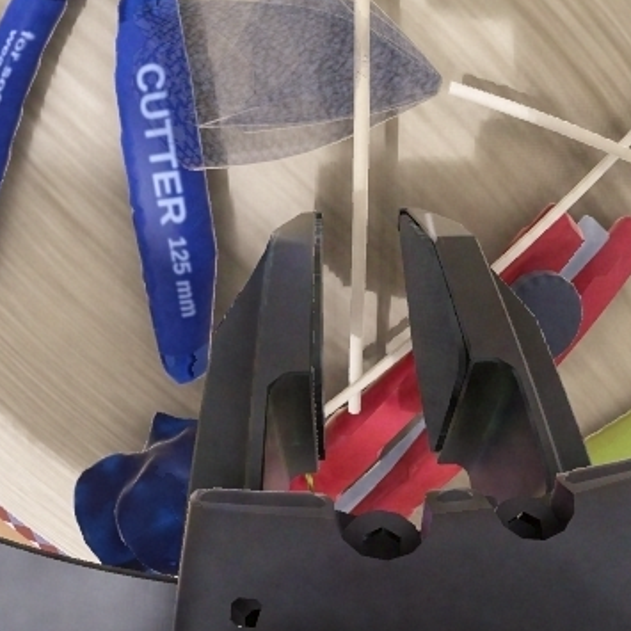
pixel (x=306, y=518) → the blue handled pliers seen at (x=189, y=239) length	0.08 m
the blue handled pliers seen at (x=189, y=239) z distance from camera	0.10 m
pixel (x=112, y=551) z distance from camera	0.10 m
